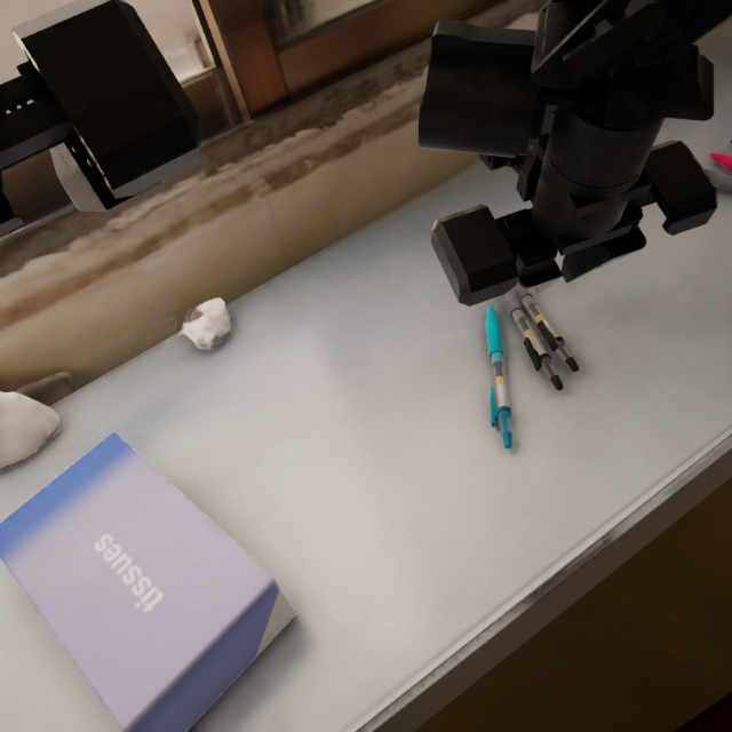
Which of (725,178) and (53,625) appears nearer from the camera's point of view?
(53,625)

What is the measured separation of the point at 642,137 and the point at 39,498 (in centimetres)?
44.8

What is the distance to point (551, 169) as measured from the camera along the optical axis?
1.338 ft

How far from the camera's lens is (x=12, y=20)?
0.551m

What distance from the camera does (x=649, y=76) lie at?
34.6cm

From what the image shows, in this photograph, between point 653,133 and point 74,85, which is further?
point 653,133

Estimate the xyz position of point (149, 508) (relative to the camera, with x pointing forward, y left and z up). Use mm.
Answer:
(459, 144, -95)

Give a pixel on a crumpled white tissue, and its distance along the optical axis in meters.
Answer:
[215,331], 0.627 meters

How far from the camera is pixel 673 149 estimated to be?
46.9cm

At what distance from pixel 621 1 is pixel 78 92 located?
23.2 cm

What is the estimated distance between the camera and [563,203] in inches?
16.46

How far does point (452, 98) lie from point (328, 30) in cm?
34.4

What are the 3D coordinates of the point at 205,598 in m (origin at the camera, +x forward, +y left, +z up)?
(0.405, 0.094, -0.136)

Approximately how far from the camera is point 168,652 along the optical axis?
387 millimetres

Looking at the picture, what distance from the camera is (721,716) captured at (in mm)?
650

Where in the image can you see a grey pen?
(553,337)

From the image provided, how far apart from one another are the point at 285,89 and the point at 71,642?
0.505 m

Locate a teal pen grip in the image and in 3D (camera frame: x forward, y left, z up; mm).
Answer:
(494, 323), at (563, -105, 35)

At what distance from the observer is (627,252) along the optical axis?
47.6 centimetres

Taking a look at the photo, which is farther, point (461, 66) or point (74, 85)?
point (461, 66)
